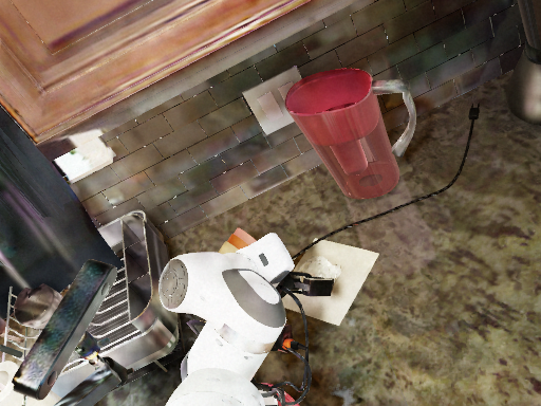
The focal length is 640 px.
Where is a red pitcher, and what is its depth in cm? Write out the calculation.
Location: (349, 140)
Opposite edges: (329, 69), (399, 171)
Apparent size = √((399 - 329)² + (171 - 69)²) = 124 px
True size ≈ 24.1 cm
Distance = focal length × true size / apparent size = 640 × 24.1 / 124 = 124.4 cm
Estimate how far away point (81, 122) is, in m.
0.867
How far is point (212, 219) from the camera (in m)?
1.414
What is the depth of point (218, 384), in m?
0.635
